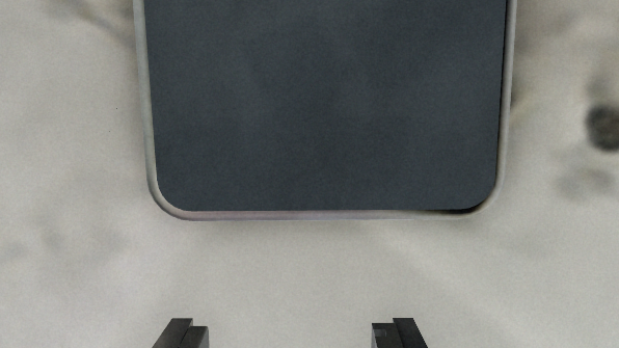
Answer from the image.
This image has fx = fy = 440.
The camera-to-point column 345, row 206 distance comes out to 9.7 cm.
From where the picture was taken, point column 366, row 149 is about 9.5 cm away.
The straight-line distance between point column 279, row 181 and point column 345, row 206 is 1.5 cm.
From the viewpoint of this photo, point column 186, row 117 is 9.4 cm away.
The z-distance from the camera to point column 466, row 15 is 8.8 cm.
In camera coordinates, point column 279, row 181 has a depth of 9.6 cm.
